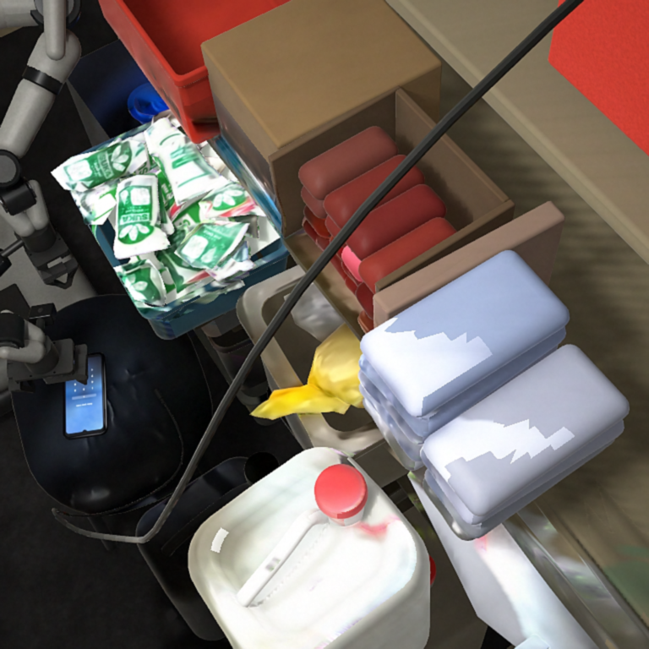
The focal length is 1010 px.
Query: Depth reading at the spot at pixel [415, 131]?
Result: 1.32 m.
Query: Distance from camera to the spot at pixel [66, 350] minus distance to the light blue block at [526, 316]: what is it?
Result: 0.60 m.
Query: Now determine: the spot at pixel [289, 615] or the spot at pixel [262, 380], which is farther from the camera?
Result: The spot at pixel [262, 380].
